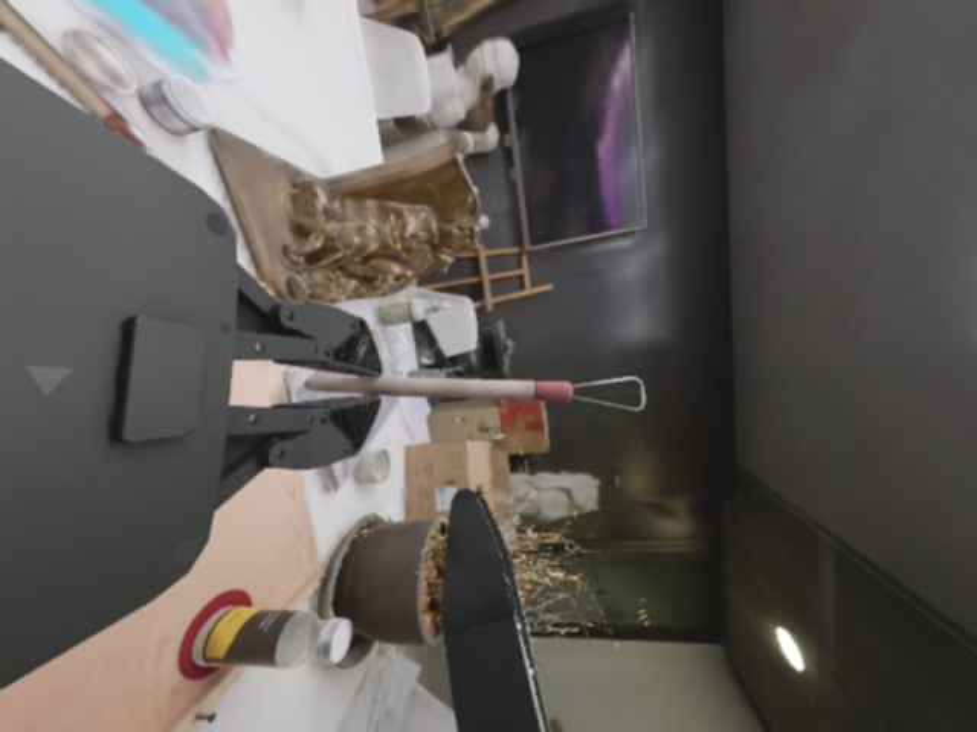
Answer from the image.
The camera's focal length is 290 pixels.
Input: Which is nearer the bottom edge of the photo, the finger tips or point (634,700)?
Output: Point (634,700) is nearer the bottom of the photo than the finger tips.
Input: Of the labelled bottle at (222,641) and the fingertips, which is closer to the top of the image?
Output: The fingertips are nearer the top of the image than the labelled bottle at (222,641).
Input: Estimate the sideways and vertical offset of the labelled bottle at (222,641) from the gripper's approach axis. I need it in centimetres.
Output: To line the gripper up with the labelled bottle at (222,641) in its own frame, it should move 26.8 cm to the left and 31.2 cm down.
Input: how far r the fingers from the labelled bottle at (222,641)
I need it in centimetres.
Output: The fingertips are 44.7 cm from the labelled bottle at (222,641).
